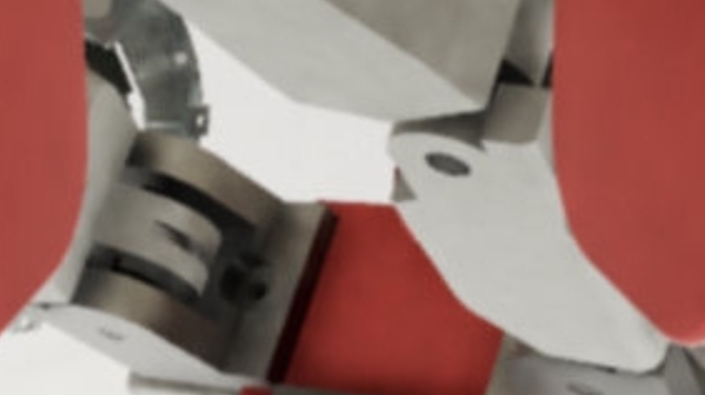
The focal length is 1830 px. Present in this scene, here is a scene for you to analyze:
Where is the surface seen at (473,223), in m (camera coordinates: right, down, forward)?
(0.016, 0.003, 0.239)

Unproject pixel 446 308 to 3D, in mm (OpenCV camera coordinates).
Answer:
(17, 20, 336)

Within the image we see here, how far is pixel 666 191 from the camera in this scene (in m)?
0.12

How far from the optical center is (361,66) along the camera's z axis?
0.688ft

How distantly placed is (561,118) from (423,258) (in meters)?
0.21

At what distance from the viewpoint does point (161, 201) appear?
0.34 m

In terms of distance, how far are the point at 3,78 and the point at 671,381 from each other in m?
0.18

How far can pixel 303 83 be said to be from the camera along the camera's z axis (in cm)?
21.9

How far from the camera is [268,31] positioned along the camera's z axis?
0.21m

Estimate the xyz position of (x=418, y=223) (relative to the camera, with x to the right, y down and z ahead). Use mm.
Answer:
(9, 4, 245)

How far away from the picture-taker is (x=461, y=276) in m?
0.26

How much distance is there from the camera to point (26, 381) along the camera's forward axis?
1309mm

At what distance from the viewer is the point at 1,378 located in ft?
4.21

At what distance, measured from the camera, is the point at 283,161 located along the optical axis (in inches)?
64.93

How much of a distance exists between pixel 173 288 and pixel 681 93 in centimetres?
24.6
